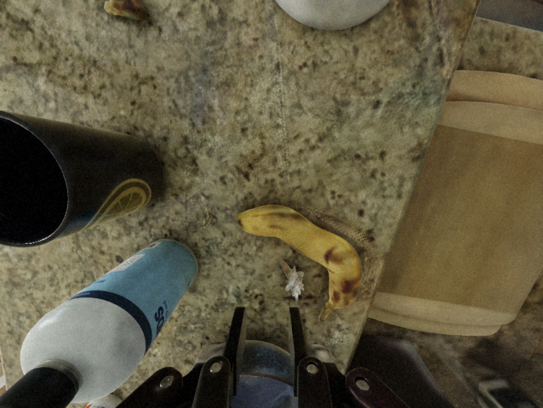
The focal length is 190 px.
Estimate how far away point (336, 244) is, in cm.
19.3
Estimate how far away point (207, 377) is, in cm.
7.3
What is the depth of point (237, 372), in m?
0.09
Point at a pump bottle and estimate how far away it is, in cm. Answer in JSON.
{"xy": [139, 308], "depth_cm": 13.2}
